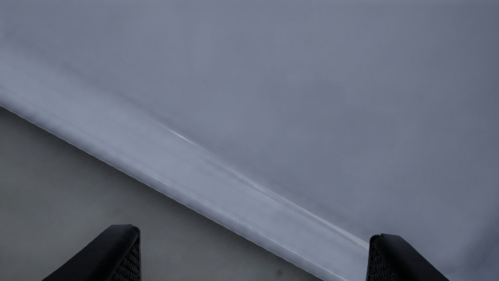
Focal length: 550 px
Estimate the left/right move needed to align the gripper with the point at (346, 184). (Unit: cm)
Right by 2.8 cm
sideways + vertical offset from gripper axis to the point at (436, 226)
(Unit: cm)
Right by 5.8 cm, then down by 1.9 cm
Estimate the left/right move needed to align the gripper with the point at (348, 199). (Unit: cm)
Right by 2.9 cm
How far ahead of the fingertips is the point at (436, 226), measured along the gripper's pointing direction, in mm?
Approx. 51 mm
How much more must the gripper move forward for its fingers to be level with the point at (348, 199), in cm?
Approx. 5.1 cm
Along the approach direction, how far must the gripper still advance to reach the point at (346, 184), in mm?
Approx. 51 mm
